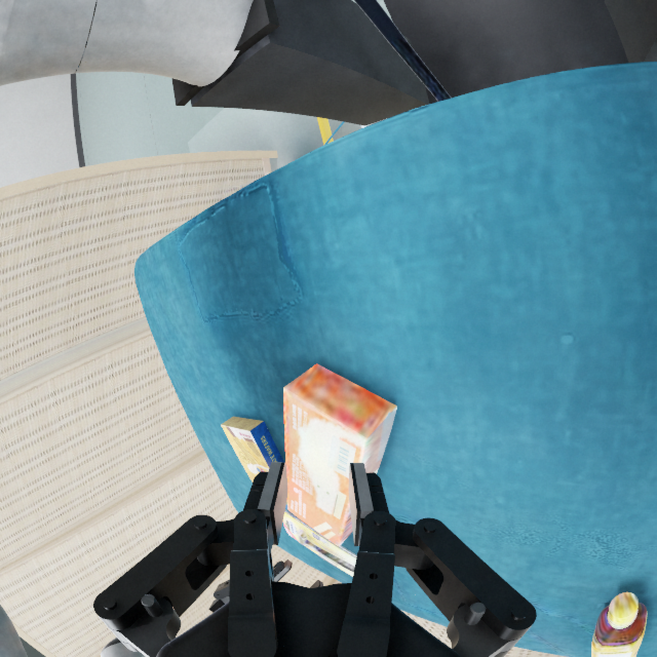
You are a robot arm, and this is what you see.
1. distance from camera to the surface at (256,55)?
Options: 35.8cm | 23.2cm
23.2cm
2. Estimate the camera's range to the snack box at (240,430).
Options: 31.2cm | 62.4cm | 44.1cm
44.1cm
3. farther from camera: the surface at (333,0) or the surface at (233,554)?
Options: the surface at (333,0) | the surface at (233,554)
the surface at (333,0)
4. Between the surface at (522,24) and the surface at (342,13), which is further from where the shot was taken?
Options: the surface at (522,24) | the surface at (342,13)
the surface at (522,24)
